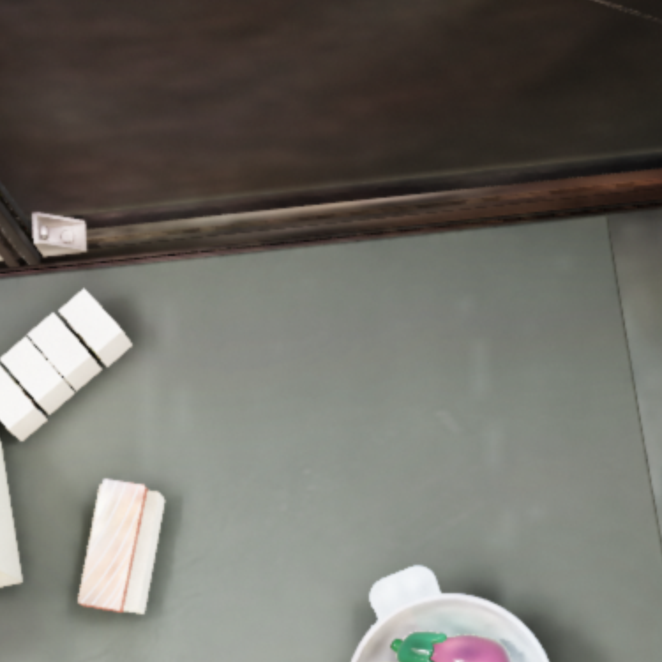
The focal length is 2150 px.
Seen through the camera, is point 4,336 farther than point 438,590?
Yes

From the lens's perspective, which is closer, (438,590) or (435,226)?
(438,590)

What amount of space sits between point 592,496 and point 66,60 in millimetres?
417

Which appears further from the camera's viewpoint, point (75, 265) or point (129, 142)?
point (75, 265)

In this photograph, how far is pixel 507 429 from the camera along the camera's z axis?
1.294 metres

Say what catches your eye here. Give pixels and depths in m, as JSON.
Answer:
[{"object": "toy salmon slice", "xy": [112, 509], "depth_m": 1.268}]

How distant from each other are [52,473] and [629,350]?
35.9 centimetres

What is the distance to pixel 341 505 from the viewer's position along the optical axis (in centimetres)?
129.1

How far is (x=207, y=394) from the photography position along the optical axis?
4.322 feet

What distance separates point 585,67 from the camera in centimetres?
115.9

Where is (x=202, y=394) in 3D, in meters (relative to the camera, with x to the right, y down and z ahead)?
(-0.079, 0.039, 1.318)

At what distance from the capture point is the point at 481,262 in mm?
1324

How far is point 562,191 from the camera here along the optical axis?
51.83 inches

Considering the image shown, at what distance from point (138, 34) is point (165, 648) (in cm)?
39.6

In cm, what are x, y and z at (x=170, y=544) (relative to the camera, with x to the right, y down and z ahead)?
(-9.7, 12.9, 129.5)

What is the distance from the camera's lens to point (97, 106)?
1.156m

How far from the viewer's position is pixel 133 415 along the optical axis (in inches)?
51.90

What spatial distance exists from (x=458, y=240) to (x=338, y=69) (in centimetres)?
22.5
